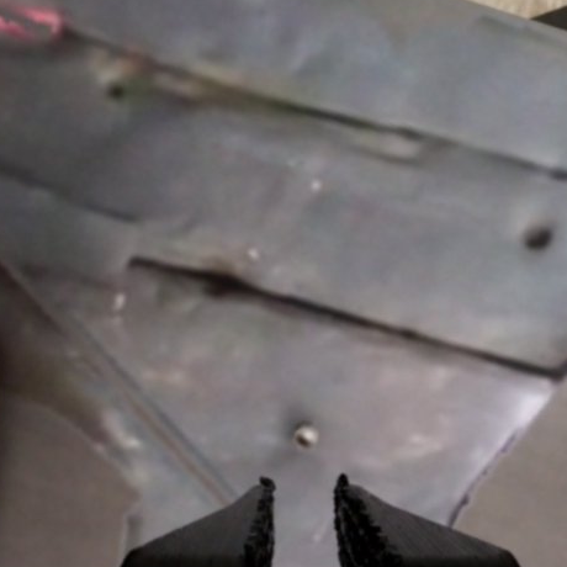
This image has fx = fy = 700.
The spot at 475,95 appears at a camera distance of 20 cm.
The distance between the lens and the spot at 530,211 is 21 cm.
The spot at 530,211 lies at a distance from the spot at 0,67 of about 16 cm.
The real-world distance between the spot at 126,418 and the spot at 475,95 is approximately 15 cm.
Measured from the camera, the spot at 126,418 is 23 cm away.
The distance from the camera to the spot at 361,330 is 22 cm.
